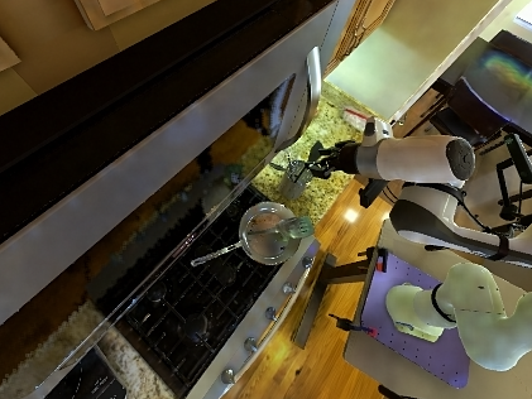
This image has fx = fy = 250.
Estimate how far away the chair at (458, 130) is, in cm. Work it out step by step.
Real span ~ 45.9 cm
Endpoints: (434, 107), (477, 148)
Apparent span = sqrt((477 - 434)**2 + (148 - 107)**2) = 59 px
Distance from the camera = focal length * real span / apparent span = 250 * 45.9 / 59 = 194.5 cm
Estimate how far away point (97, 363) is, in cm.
79.5
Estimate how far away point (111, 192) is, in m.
0.203
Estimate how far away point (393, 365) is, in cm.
90.5
